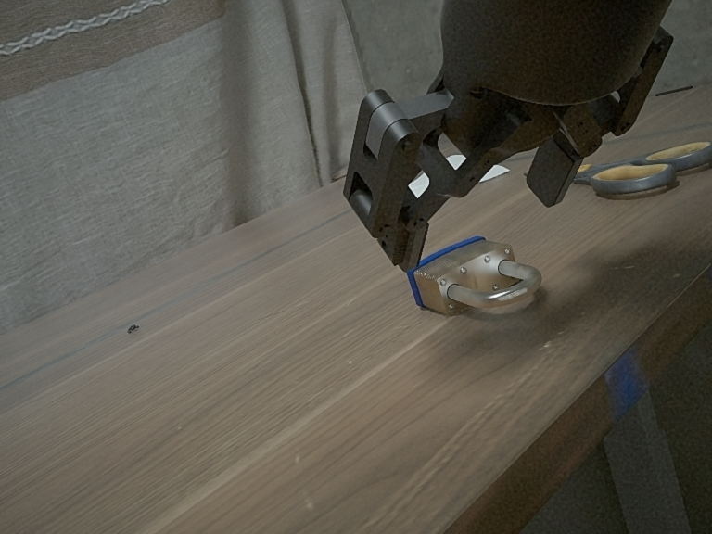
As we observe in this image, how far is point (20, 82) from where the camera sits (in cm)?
84.1

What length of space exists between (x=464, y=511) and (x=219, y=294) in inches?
17.40

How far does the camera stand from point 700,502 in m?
1.06

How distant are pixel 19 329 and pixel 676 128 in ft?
2.37

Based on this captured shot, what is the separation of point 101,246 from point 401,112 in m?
0.72

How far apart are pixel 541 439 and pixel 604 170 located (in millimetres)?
339

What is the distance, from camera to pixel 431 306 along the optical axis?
0.40 metres

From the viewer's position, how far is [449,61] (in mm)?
256

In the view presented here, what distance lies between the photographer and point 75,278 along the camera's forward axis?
34.44 inches

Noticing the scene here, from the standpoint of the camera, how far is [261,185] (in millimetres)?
1080

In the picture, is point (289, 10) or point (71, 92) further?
point (289, 10)

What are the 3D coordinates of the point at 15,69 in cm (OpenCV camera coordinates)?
(-40.1, -23.2, 83.7)

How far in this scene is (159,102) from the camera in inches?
37.22

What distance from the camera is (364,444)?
0.923ft

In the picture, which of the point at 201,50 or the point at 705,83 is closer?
the point at 705,83

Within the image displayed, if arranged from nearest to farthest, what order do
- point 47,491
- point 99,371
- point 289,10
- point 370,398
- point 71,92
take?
point 370,398 < point 47,491 < point 99,371 < point 71,92 < point 289,10

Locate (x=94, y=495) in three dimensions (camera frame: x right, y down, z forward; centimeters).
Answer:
(-11.8, 10.3, 32.1)

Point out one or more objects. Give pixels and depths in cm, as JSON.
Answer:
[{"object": "grey scissors", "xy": [622, 183], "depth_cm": 47.7}]
